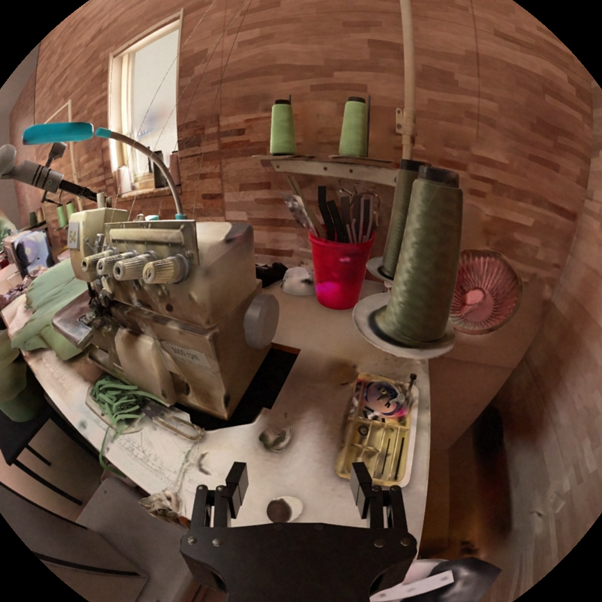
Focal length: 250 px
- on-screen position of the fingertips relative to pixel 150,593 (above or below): above
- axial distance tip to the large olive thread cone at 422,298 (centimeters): 9.4
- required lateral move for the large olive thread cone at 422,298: right
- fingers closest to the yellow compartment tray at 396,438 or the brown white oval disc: brown white oval disc
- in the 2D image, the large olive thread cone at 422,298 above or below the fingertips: above
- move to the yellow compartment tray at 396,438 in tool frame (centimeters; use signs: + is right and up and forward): 10.7, -4.6, 11.9
